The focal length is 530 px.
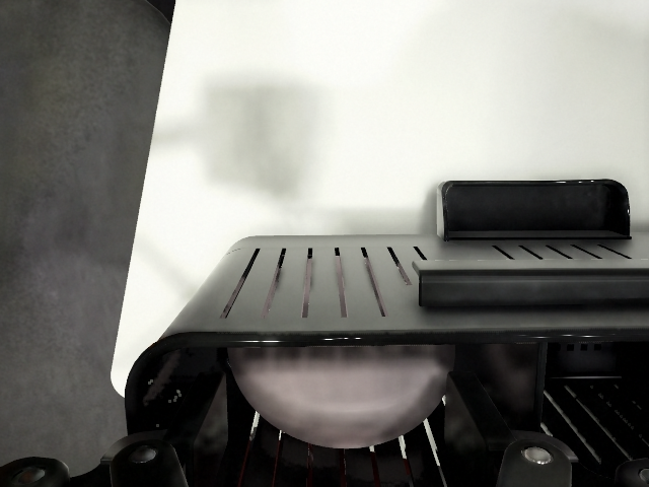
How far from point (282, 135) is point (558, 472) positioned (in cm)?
16.2

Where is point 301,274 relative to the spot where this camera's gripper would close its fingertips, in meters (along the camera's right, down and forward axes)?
(-0.010, -0.033, 0.017)

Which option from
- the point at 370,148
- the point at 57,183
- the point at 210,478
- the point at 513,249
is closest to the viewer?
the point at 210,478

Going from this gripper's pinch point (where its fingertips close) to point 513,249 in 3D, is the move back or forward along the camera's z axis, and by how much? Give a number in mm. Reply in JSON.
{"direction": "forward", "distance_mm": 46}

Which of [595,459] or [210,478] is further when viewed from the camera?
[595,459]

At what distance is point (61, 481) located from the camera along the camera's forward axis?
9.4 centimetres

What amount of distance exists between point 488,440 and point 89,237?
1.496 feet

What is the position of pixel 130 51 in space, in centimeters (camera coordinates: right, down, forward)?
(-16.9, -16.8, 46.3)

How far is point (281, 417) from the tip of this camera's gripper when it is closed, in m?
0.017

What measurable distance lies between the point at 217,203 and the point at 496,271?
0.128 m

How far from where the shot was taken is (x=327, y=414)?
0.469 ft

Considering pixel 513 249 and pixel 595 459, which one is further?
pixel 513 249

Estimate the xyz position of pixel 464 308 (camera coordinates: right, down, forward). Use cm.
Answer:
(3.6, 1.7, 13.5)

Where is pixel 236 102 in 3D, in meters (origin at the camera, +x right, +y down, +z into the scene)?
(-0.036, -0.057, 0.217)

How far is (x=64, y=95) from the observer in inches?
18.40

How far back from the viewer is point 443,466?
16.3 cm

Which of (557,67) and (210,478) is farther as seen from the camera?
(557,67)

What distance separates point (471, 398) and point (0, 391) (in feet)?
1.731

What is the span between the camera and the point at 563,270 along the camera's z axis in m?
0.137

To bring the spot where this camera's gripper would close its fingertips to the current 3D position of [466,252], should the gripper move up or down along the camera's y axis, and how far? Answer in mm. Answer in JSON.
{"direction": "up", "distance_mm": 40}

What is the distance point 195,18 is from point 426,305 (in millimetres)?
150

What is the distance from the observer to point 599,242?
8.09 inches

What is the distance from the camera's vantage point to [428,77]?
0.215m

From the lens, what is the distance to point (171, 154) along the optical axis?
0.723 ft

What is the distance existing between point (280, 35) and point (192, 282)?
0.360ft

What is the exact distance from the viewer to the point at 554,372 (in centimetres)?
22.1

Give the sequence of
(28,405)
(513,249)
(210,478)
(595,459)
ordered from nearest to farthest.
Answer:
(210,478) < (595,459) < (513,249) < (28,405)
